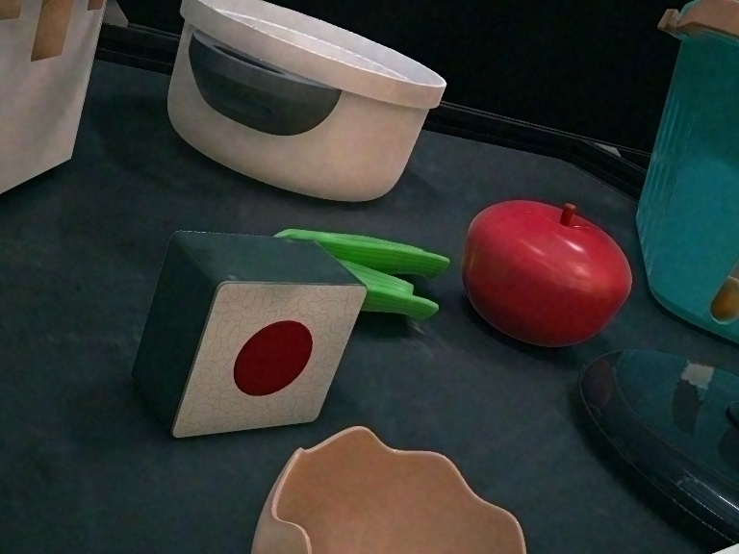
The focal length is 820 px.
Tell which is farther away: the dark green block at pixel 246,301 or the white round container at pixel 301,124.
the white round container
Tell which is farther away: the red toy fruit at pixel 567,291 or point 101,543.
the red toy fruit at pixel 567,291
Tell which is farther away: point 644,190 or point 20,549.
point 644,190
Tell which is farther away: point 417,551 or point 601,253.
point 601,253
